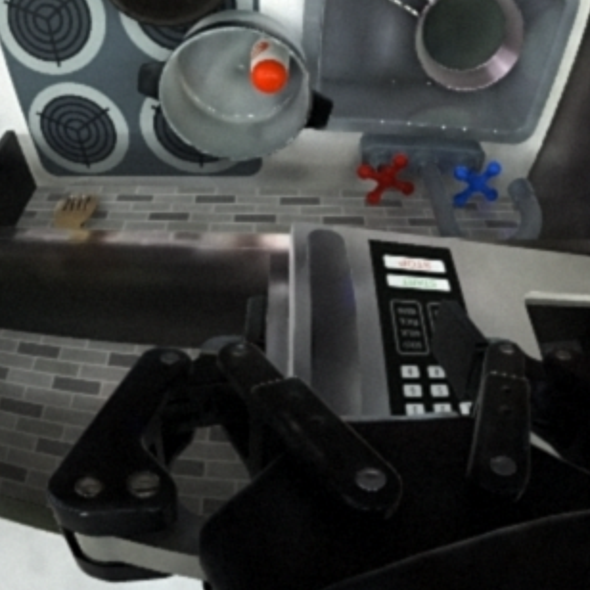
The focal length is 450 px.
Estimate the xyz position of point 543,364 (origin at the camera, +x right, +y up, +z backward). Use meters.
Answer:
(0.076, -0.024, -0.123)

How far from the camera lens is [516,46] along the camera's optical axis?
1.245 feet

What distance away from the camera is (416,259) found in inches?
8.99

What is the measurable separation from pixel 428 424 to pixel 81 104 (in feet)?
1.420

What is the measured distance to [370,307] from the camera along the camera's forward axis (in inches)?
8.10

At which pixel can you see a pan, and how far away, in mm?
(451,46), 401 mm

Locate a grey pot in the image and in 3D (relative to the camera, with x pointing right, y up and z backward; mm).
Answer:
(209, 98), at (-80, 182, -383)

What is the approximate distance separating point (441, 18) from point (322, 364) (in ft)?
1.312

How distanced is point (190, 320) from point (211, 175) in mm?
203

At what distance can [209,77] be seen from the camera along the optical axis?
36.4 centimetres

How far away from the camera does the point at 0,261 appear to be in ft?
0.893

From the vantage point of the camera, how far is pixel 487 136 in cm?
41.6

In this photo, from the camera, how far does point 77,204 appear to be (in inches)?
17.39

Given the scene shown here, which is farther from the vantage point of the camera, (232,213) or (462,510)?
(232,213)

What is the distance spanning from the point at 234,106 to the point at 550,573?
420mm

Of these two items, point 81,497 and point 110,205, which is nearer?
point 81,497

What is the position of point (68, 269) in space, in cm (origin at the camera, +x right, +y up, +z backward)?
(-15.4, 1.4, -27.7)

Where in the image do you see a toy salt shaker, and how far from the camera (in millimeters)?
(274,68), 305 millimeters

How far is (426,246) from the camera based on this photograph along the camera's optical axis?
235 mm

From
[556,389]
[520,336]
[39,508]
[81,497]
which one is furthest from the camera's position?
[520,336]
